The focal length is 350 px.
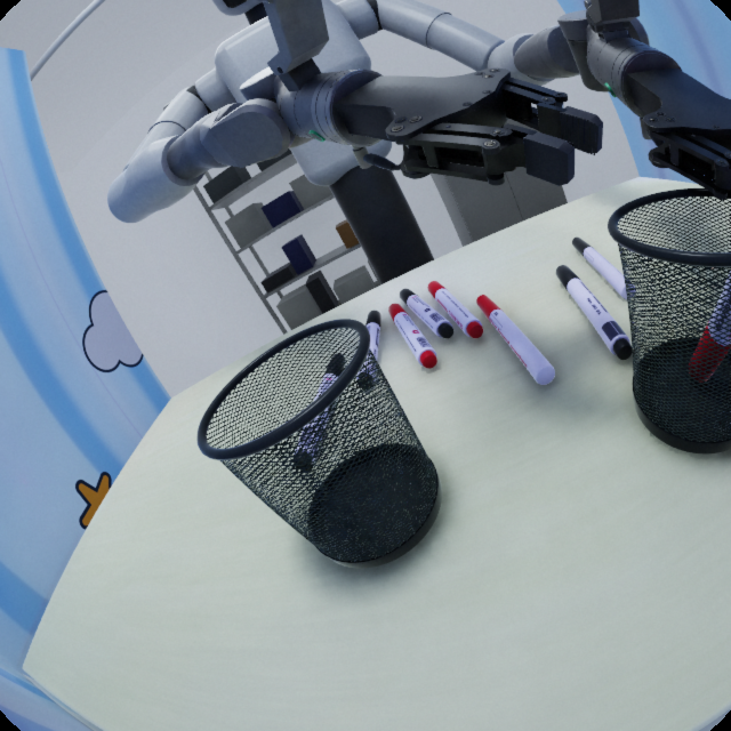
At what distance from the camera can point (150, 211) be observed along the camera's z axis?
396 millimetres

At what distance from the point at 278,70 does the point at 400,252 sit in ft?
1.626

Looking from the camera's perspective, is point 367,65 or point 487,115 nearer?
point 487,115

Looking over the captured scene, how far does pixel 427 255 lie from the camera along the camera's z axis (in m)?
0.679

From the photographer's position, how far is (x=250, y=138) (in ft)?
0.780

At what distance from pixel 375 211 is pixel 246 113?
42.5 cm

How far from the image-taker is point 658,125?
94 mm

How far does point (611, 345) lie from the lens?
183 millimetres

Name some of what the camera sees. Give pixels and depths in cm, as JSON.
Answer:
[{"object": "black mesh pen holder", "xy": [362, 530], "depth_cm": 14.1}, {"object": "white marker", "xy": [414, 337], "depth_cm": 30.9}]

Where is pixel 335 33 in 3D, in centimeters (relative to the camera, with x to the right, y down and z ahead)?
(-5.3, -58.3, 40.8)

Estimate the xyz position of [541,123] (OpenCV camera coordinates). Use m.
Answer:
(0.081, -0.111, 0.118)

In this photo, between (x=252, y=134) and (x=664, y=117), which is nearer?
(x=664, y=117)

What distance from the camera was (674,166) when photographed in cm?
10.1

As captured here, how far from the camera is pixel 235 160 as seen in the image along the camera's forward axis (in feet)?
0.887

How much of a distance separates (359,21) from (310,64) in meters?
0.502

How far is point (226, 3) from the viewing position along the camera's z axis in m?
0.348

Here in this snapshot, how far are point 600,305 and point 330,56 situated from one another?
589mm

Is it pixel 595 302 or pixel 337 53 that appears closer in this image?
pixel 595 302
